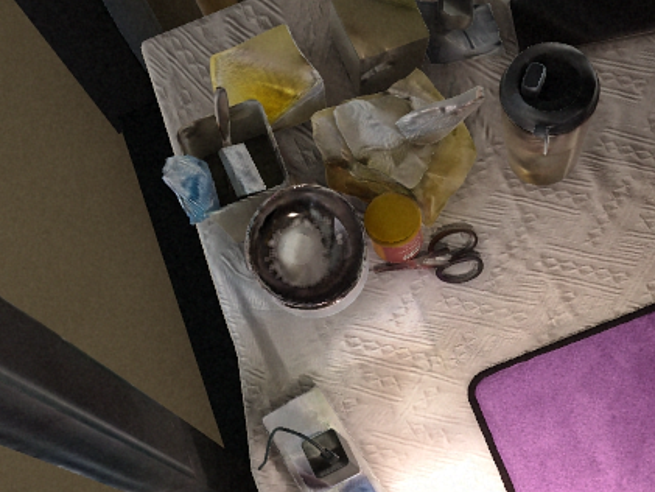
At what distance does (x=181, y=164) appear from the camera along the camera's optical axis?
98.6 cm

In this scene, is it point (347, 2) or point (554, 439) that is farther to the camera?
point (347, 2)

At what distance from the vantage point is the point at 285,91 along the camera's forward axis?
110.6 cm

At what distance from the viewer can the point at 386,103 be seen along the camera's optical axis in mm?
1084

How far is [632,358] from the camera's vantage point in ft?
3.327

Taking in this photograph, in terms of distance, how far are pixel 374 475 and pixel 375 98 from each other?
15.42 inches

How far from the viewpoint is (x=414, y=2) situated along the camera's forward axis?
43.62 inches

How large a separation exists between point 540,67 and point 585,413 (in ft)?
1.093

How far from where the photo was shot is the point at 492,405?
101.9 cm

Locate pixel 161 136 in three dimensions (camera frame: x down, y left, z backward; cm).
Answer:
(-20.7, 31.5, -196.6)

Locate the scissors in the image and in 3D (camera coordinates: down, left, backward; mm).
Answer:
[428,262], at (17, -105, -1076)

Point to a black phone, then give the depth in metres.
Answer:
(591, 5), 1.144 metres

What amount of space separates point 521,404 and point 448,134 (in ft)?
0.941

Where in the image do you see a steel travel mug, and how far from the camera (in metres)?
(526, 150), 0.997 metres

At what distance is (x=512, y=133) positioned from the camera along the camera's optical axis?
982 millimetres

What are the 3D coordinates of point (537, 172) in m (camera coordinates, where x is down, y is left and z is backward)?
(-0.074, -0.210, -1.047)

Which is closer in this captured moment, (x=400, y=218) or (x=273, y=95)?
(x=400, y=218)

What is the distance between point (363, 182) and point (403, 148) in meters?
0.055

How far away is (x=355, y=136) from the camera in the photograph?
1.071 metres
